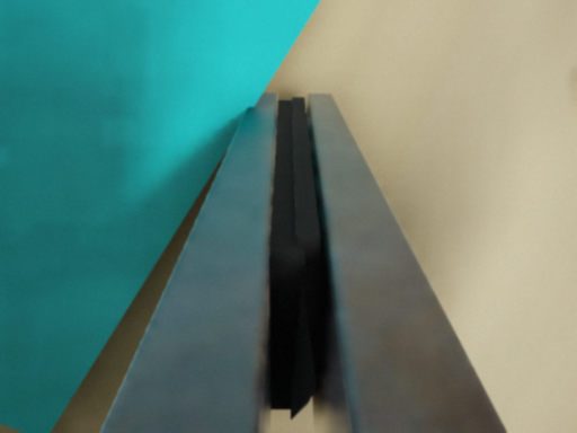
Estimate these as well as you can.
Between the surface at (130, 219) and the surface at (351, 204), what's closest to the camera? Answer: surface at (351, 204)
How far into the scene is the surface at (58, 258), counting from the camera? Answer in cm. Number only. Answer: 5.9
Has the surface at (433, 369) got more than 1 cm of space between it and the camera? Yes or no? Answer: yes
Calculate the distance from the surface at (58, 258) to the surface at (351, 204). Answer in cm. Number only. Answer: 4.5
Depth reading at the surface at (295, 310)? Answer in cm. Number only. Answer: 3.7
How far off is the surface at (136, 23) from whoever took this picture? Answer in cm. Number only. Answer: 5.6
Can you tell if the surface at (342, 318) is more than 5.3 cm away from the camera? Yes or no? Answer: no
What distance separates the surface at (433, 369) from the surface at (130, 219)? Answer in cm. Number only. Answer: 4.9
